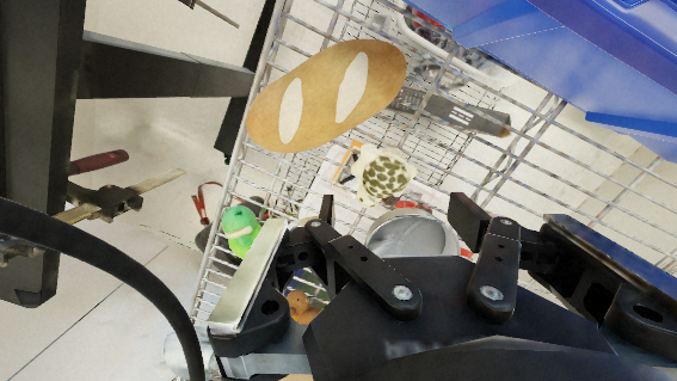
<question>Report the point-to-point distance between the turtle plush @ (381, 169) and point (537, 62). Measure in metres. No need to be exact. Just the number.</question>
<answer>0.13</answer>
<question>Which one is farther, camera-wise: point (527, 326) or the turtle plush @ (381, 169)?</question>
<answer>turtle plush @ (381, 169)</answer>
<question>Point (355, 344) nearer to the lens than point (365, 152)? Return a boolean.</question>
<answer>true</answer>
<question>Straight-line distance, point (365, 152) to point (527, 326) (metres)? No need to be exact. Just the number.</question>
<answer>0.16</answer>
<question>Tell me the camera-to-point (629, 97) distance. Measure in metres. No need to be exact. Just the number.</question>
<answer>0.15</answer>
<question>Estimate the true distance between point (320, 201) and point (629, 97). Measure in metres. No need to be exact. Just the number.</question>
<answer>0.62</answer>
